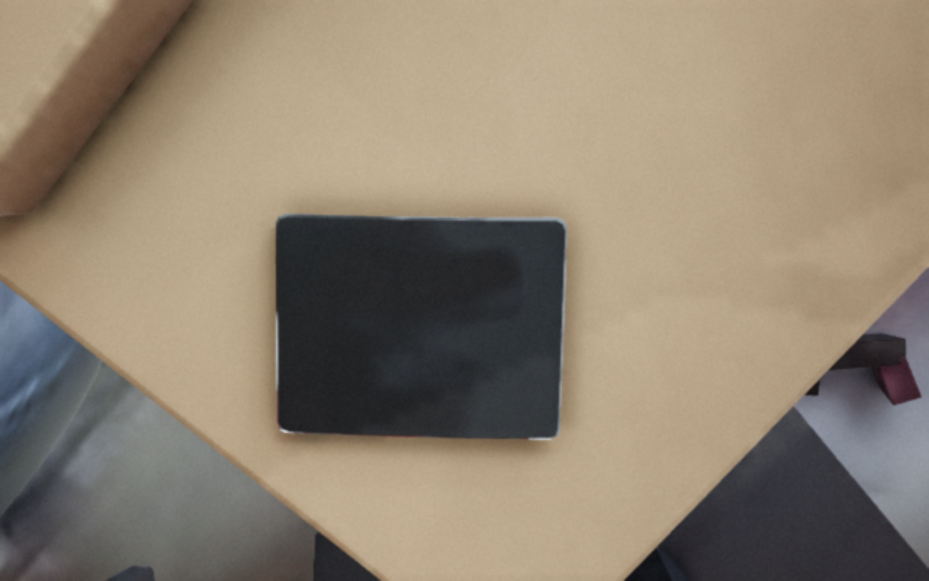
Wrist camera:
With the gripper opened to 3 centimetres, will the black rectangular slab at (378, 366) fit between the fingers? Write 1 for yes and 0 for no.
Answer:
0
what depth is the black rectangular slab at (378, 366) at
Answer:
Around 7.1 inches
